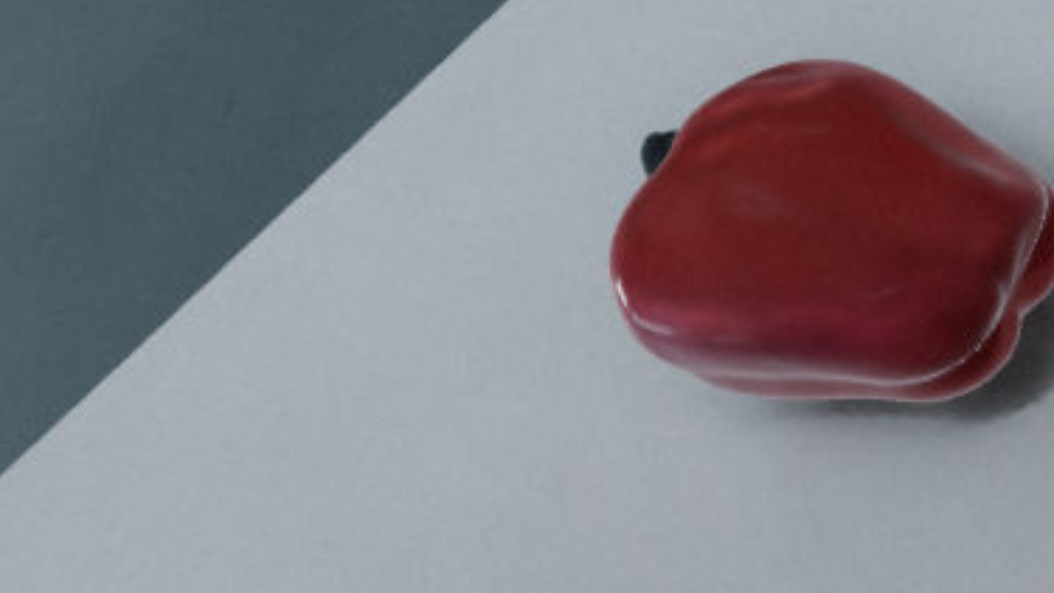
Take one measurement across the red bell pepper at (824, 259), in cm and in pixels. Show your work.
Actual size ≈ 6.2 cm
Endpoints: (757, 395), (911, 87)
Size in pixels = √((911 − 757)² + (395 − 87)²) = 344 px
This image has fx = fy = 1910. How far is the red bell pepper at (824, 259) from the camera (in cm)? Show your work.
Distance from the camera = focal length × actual size ÷ size in pixels = 1910 × 6.2 ÷ 344 = 34.4 cm
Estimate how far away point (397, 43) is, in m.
1.847
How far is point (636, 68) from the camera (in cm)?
44.6
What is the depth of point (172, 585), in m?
0.478
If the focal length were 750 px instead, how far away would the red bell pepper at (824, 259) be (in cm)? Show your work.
Distance from the camera = focal length × actual size ÷ size in pixels = 750 × 6.2 ÷ 344 = 13.5 cm
